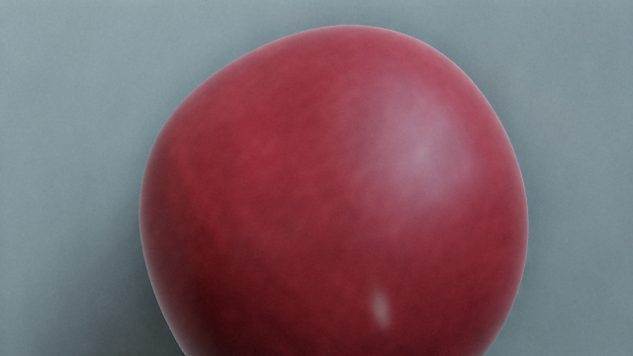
**Given the spot at (x=492, y=119) and the spot at (x=57, y=302), return the one farther from the camera.**
the spot at (x=57, y=302)

**Given the spot at (x=36, y=73) and the spot at (x=477, y=318), return the one farther from the camera.**
the spot at (x=36, y=73)

**Give the depth of the spot at (x=467, y=0) relative to the camera. A rough figure will do. Spell it out.**
fourteen centimetres

**Would you say the spot at (x=52, y=191) sits under 40 centimetres away from the camera? Write 1 for yes and 0 for no.**
1

**Could you work out the distance between the spot at (x=57, y=302) and the spot at (x=627, y=166)? A rough figure will do. Spell it out.**
thirteen centimetres

**Depth to the spot at (x=627, y=166), please. A rough figure will do. Spell it out.**
fourteen centimetres

